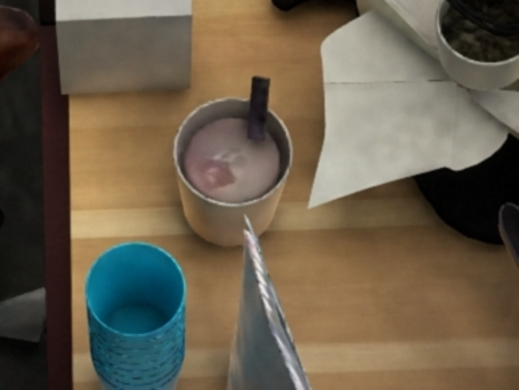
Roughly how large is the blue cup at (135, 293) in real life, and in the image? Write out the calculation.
True size ≈ 8.0 cm
Edges: (135, 242), (135, 341)
Apparent size = 341 − 242 = 99 px
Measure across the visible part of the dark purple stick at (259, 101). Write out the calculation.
True size ≈ 5.4 cm
Edges: (256, 139), (261, 77)
Apparent size = √((261 − 256)² + (139 − 77)²) = 62 px
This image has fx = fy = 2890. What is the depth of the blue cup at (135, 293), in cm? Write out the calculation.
Distance = focal length × true size / apparent size = 2890 × 8.0 / 99 = 233.5 cm
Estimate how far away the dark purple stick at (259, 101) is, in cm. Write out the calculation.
Distance = focal length × true size / apparent size = 2890 × 5.4 / 62 = 251.7 cm
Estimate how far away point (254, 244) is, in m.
2.24
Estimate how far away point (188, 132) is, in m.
2.45
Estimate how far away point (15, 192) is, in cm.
364.7
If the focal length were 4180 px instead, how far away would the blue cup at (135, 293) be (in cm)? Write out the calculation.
Distance = focal length × true size / apparent size = 4180 × 8.0 / 99 = 337.8 cm
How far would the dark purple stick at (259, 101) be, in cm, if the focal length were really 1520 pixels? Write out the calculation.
Distance = focal length × true size / apparent size = 1520 × 5.4 / 62 = 132.4 cm
